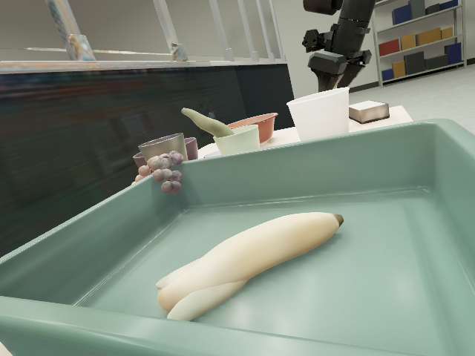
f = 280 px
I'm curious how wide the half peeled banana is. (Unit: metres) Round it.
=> 0.03
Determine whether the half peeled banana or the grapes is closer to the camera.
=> half peeled banana
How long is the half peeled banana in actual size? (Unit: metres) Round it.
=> 0.14
